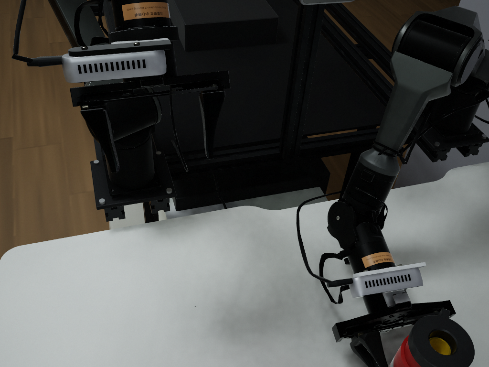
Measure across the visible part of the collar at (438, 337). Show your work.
True span ≈ 6.8 cm
Endpoints: (408, 337), (470, 337)
Span in pixels = 470 - 408 = 62 px
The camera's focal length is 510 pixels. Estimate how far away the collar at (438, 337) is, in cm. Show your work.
Distance from the camera = focal length × true span / span in pixels = 510 × 6.8 / 62 = 55.9 cm
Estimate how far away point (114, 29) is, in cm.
122.9
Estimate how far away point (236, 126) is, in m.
1.004
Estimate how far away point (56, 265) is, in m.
0.755
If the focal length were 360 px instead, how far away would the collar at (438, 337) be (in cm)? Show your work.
Distance from the camera = focal length × true span / span in pixels = 360 × 6.8 / 62 = 39.5 cm
